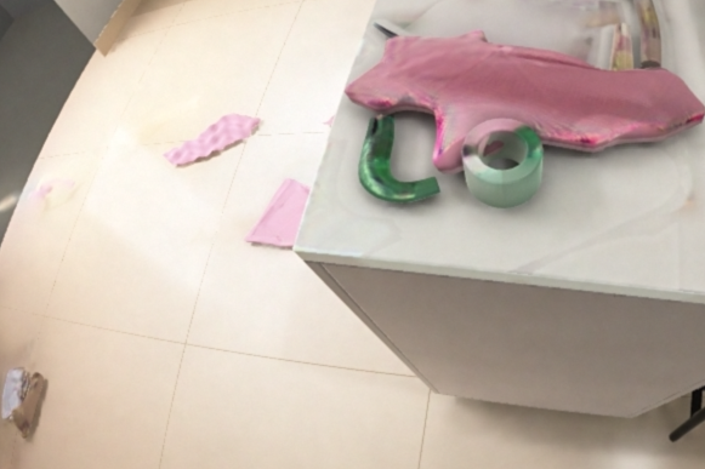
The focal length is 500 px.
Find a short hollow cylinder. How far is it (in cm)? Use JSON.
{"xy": [507, 186], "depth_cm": 28.9}
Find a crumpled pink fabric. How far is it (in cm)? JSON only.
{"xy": [482, 81], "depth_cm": 33.0}
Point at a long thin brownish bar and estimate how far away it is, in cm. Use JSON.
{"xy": [647, 21], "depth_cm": 34.0}
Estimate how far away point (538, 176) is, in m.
0.298
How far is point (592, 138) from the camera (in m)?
0.300
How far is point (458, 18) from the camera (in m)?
0.393
